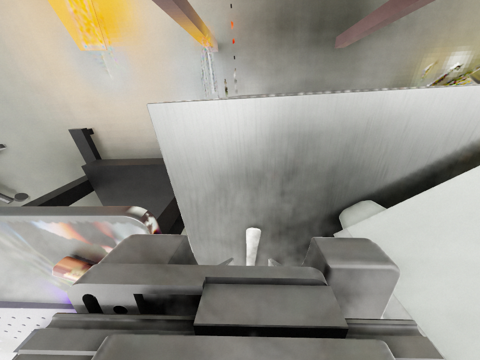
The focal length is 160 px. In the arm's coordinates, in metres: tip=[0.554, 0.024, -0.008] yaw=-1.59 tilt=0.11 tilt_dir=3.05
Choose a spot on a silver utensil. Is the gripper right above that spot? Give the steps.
Silver utensil: at (253, 232)
Going straight down, the gripper lands at: (252, 231)
Error right in the picture ≈ 0.001 m
Error up in the picture ≈ -0.003 m
Picture right, in the arm's axes = (cos(yaw), sin(yaw)) = (cos(-1.59), sin(-1.59)) = (-0.019, -1.000)
Picture up, in the arm's axes = (-sin(yaw), cos(yaw)) = (1.000, -0.019)
Move = error right × picture right + error up × picture up = 0.001 × (-0.019, -1.000) + (-0.003) × (1.000, -0.019) = (-0.003, -0.001) m
Goal = tip + move = (0.554, 0.024) + (-0.003, -0.001) = (0.551, 0.023) m
Distance to move = √((-0.003)² + (-0.001)²) = 0.003 m
Lined up (within 0.02 m)? 0.003 < 0.02, so yes
